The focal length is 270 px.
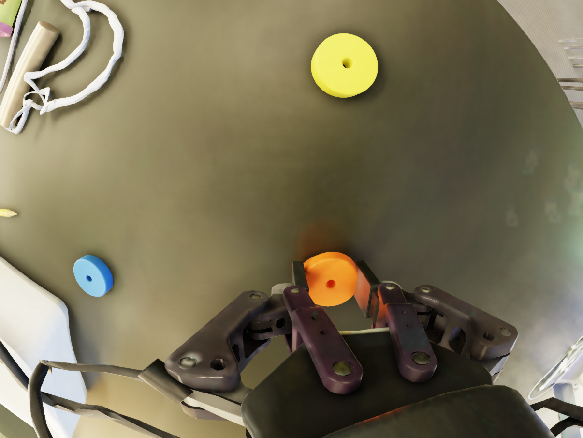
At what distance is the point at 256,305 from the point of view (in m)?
0.109

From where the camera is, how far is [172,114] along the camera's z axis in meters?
0.143

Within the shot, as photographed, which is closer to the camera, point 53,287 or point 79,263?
point 79,263

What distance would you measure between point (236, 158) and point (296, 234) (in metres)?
0.062

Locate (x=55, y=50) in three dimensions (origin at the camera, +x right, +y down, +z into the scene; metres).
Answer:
(-0.176, -0.127, 0.115)

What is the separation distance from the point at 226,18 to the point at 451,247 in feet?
0.733

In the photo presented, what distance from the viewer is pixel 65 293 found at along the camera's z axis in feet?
0.630

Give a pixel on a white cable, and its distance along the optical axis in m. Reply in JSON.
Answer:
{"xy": [77, 7], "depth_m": 0.097}

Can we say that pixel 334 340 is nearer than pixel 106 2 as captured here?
Yes

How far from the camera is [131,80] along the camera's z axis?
0.132m

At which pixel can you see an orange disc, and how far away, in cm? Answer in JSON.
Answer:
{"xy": [339, 283], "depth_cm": 16.0}

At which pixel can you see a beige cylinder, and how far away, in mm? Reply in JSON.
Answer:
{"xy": [48, 37], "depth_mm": 99}

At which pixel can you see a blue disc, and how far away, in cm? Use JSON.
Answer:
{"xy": [90, 277], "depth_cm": 17.6}

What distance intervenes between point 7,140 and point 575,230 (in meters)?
0.604

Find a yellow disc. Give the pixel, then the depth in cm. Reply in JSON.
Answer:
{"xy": [354, 49], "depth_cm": 12.2}

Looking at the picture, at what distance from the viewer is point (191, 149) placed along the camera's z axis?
0.497ft

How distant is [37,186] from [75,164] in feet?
0.187

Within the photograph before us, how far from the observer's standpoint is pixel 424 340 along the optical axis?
3.03 inches

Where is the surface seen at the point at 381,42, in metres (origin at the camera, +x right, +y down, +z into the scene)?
(0.055, -0.106, 0.131)

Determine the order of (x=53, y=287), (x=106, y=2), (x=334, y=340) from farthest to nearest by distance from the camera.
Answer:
1. (x=53, y=287)
2. (x=106, y=2)
3. (x=334, y=340)

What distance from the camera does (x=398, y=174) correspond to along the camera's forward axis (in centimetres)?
16.1

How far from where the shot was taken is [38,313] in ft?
0.511
